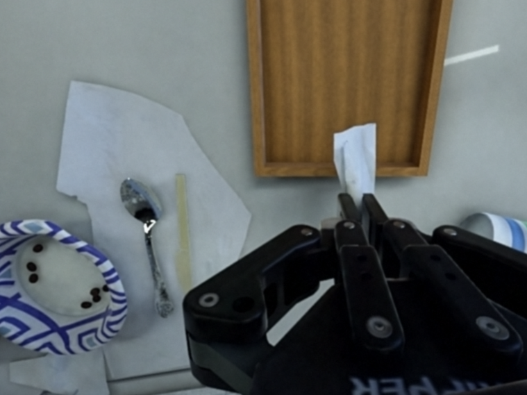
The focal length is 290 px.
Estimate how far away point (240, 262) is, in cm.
9.8
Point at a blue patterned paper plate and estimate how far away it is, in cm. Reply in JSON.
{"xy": [73, 328], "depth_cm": 31.6}
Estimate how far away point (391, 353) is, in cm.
6.3
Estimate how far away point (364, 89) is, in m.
0.248
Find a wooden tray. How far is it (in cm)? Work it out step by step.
Pixel: (366, 27)
Edge pixels: (261, 29), (429, 28)
Size in pixels = √((429 − 261)² + (29 − 28)²) = 168 px
Real size ≈ 13.4 cm
Depth = focal length × real size ÷ size in pixels = 290 × 13.4 ÷ 168 = 23.1 cm
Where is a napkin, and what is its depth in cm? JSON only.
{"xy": [355, 148], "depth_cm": 18.2}
